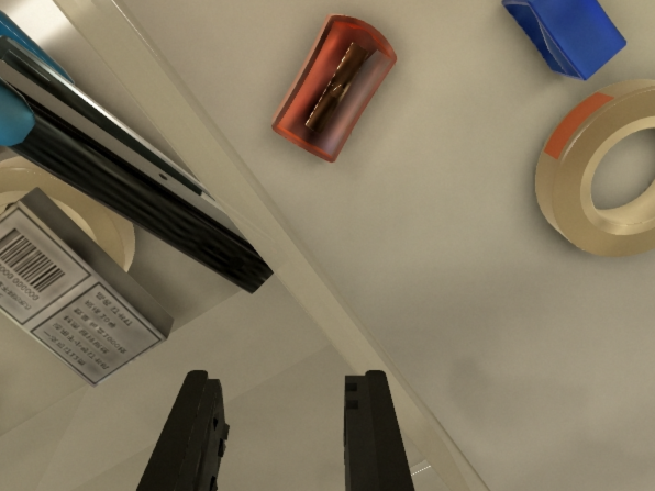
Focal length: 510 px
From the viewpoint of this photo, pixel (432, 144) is 5.8 inches away.
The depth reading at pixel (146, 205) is 4.9 inches.
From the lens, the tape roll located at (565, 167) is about 5.5 inches away.
